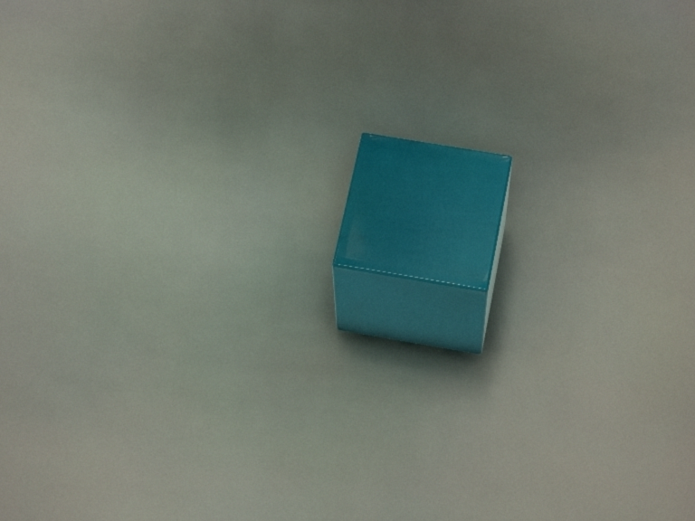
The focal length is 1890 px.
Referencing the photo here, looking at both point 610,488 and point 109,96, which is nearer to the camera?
point 610,488

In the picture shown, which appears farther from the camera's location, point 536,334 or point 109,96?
point 109,96

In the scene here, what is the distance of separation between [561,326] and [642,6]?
0.105 meters

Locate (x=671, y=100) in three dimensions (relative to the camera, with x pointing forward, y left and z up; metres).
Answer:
(0.535, -0.091, 0.045)

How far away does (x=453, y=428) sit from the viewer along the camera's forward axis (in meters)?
0.492

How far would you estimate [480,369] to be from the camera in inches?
19.67

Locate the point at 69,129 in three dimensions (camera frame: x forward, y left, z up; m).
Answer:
(0.535, 0.079, 0.037)

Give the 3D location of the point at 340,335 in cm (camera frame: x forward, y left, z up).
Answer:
(50.5, 0.2, -2.0)

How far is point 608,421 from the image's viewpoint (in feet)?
1.615

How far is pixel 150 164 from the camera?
530 mm

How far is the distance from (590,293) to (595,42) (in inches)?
3.15

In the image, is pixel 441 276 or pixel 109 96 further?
pixel 109 96

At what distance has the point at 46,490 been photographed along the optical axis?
487 mm

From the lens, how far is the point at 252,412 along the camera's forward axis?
496 mm

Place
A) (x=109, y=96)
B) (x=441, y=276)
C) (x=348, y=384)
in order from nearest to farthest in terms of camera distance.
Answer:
(x=441, y=276)
(x=348, y=384)
(x=109, y=96)

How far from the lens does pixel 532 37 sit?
545 millimetres

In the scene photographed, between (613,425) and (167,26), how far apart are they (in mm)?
174

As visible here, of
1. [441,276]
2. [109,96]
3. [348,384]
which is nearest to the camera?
[441,276]

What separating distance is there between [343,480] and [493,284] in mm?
66

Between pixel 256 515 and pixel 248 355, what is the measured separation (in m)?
0.045

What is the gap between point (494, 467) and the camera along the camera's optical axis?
19.19 inches

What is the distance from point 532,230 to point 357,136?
0.057 meters

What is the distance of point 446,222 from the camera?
475mm
